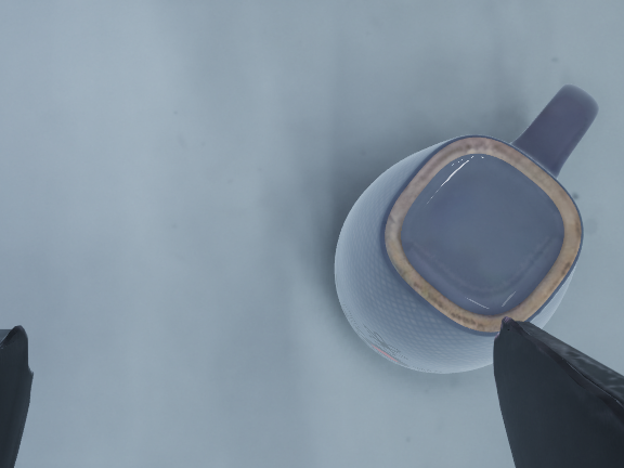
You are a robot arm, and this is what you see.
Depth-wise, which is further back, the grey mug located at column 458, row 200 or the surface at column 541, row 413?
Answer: The grey mug located at column 458, row 200
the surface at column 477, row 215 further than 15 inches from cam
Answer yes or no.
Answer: No
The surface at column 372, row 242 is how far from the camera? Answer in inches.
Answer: 7.7 inches
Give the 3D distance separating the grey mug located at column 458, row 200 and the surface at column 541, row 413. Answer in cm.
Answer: 7.4 centimetres
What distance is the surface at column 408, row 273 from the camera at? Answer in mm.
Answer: 185 millimetres
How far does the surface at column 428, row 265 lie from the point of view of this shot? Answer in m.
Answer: 0.188 metres
